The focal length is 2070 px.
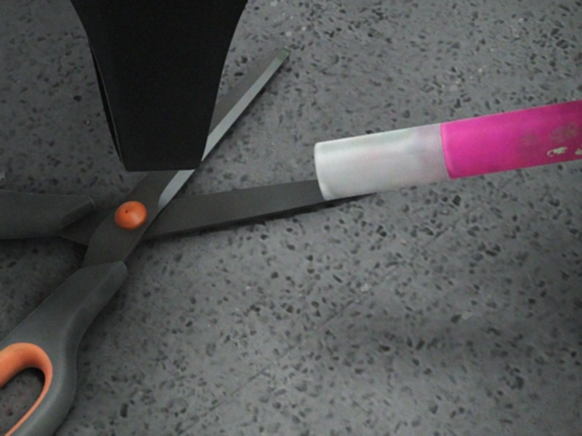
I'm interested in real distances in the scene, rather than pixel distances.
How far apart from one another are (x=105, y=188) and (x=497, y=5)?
0.14 metres

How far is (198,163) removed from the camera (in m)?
0.53

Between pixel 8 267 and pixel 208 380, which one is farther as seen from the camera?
pixel 8 267

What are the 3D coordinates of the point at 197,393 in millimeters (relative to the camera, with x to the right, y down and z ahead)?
(-28, 52, 611)

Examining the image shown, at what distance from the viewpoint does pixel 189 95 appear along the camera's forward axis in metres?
0.52

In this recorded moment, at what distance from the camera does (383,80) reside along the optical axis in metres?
0.66

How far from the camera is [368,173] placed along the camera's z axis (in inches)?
21.06

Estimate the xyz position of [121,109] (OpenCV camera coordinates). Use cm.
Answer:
(-4.2, -2.7, 51.5)

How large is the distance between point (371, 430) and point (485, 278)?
5.9 cm

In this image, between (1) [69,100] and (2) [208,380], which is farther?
(1) [69,100]

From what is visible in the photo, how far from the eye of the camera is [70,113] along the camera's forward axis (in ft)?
2.25

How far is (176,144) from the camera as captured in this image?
52.5 cm

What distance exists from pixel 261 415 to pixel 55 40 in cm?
17.4

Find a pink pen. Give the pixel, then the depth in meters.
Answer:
(521, 144), 0.527 meters

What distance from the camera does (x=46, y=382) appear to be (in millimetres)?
611

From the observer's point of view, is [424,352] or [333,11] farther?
[333,11]

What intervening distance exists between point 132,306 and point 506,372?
0.12m

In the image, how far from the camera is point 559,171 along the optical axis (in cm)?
62.7
